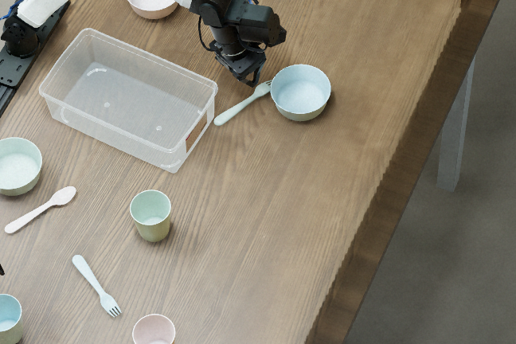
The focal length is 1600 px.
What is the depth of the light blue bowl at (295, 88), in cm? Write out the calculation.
Physical size ~ 11.6 cm
Edges: (275, 104), (327, 78)
Size in the image = sqrt((327 - 275)**2 + (104 - 78)**2) = 58 px
Depth = focal length * physical size / size in the image = 1600 * 11.6 / 58 = 320.0 cm
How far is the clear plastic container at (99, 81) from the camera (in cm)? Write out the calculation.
Physical size ~ 32.6 cm
Edges: (53, 65), (204, 132)
Size in the image = sqrt((204 - 53)**2 + (132 - 65)**2) = 165 px
Depth = focal length * physical size / size in the image = 1600 * 32.6 / 165 = 316.1 cm
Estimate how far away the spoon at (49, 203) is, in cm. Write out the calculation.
Physical size ~ 15.5 cm
Edges: (4, 229), (75, 189)
Size in the image = sqrt((75 - 4)**2 + (229 - 189)**2) = 81 px
Depth = focal length * physical size / size in the image = 1600 * 15.5 / 81 = 306.2 cm
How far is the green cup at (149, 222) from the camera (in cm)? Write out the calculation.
Physical size ~ 10.0 cm
Edges: (148, 241), (151, 189)
Size in the image = sqrt((151 - 148)**2 + (241 - 189)**2) = 52 px
Depth = focal length * physical size / size in the image = 1600 * 10.0 / 52 = 307.7 cm
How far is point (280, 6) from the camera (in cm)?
330.1
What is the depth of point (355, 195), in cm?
304.6
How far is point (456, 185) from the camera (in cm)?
393.7
